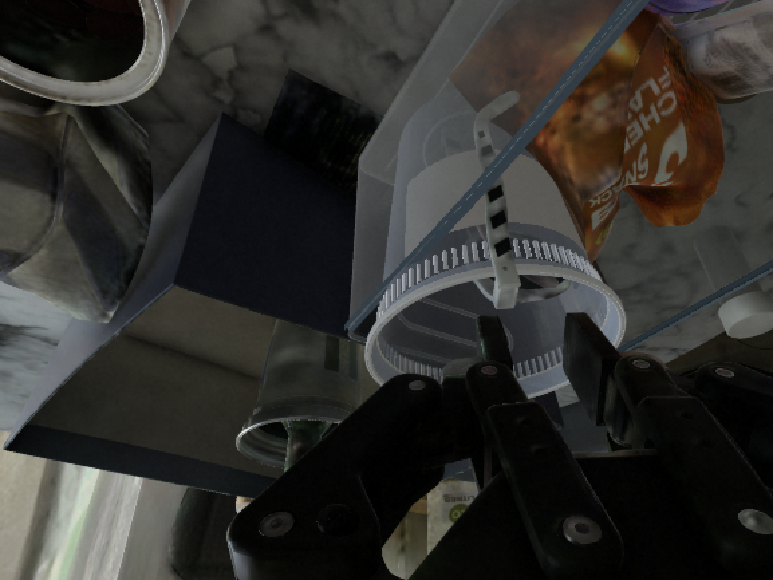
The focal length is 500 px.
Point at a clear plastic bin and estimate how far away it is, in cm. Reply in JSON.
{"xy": [441, 166], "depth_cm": 20.3}
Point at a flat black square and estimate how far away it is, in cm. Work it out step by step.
Location: (330, 142)
Edge pixels: (273, 107), (361, 152)
Span in the image = √((361 − 273)² + (152 − 107)²) = 99 px
True span ≈ 5.4 cm
Depth = focal length × true span ÷ span in the image = 500 × 5.4 ÷ 99 = 27.3 cm
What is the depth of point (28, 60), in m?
0.201
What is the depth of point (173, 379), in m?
0.466
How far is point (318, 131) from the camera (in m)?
0.292
